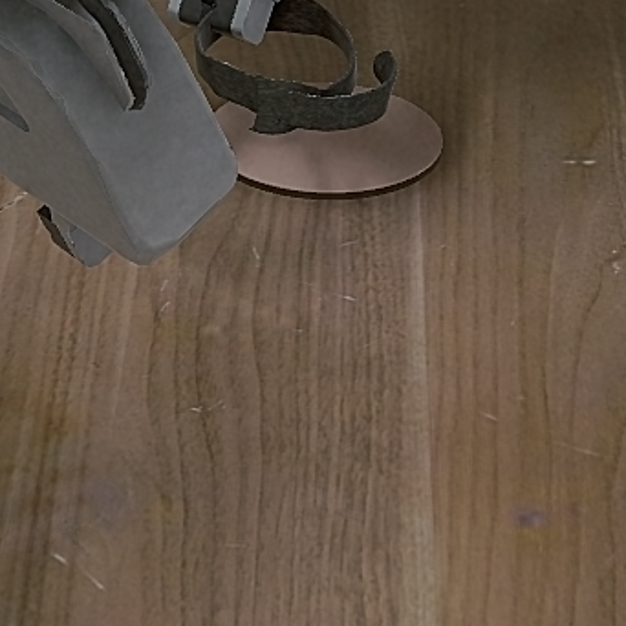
Q: what is distance between pixel (403, 604) and pixel (304, 123)
Give it in millimetres. Use a full sentence.
A: The straight-line distance between pixel (403, 604) and pixel (304, 123) is 197 millimetres.
Q: Depth reading at pixel (619, 72)? Give it in millimetres. Use a full sentence.
A: Along the camera's viewing axis, pixel (619, 72) is 1036 millimetres out.
Q: From the camera, how far is pixel (403, 277)? Give it in millimetres. Use a full sentence.
A: Looking through the camera, pixel (403, 277) is about 878 millimetres away.
Q: How far is pixel (32, 238) from me, looking through this camera? Give it in millimetres. Use a full sentence.
A: The depth of pixel (32, 238) is 893 millimetres.
Q: the depth at pixel (334, 529)? Give it in millimetres. Use a full sentence.
A: The camera is separated from pixel (334, 529) by 741 millimetres.
